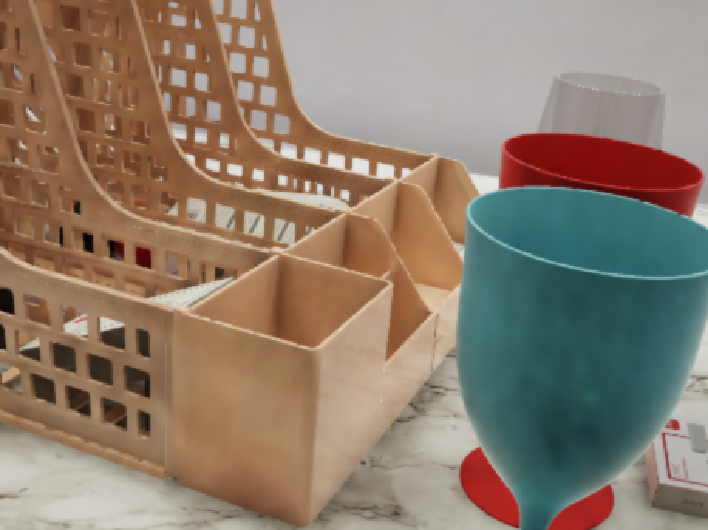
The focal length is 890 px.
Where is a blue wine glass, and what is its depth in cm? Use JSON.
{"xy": [557, 317], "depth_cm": 25.8}
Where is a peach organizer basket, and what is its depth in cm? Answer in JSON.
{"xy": [263, 394], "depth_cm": 37.2}
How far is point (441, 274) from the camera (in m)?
0.594
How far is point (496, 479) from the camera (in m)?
0.431
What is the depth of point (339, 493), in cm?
41.6
